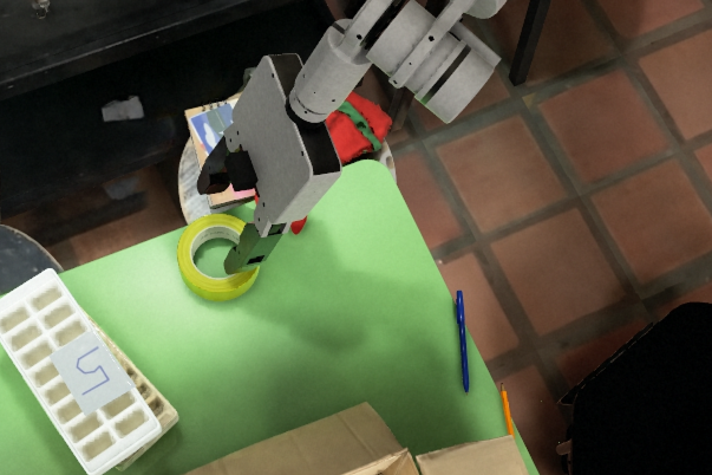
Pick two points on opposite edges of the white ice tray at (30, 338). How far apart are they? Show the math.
Actual size ≈ 10.1 cm
Edges: (1, 343), (73, 296)
Apparent size = √((73 − 1)² + (343 − 296)²) = 86 px
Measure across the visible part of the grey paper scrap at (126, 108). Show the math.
Actual size ≈ 8.0 cm
Edges: (102, 114), (141, 106)
Apparent size = √((141 − 102)² + (114 − 106)²) = 40 px
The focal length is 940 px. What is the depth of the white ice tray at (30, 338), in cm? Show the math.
Distance = focal length × actual size ÷ apparent size = 940 × 10.1 ÷ 86 = 110.4 cm
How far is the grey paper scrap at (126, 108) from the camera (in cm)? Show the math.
Distance = focal length × actual size ÷ apparent size = 940 × 8.0 ÷ 40 = 188.0 cm
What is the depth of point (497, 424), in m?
1.244
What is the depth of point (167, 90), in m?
1.923
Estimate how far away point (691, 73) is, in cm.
220.9
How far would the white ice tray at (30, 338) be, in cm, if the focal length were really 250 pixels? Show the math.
Distance = focal length × actual size ÷ apparent size = 250 × 10.1 ÷ 86 = 29.4 cm
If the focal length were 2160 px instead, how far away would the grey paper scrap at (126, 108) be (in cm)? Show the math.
Distance = focal length × actual size ÷ apparent size = 2160 × 8.0 ÷ 40 = 432.0 cm
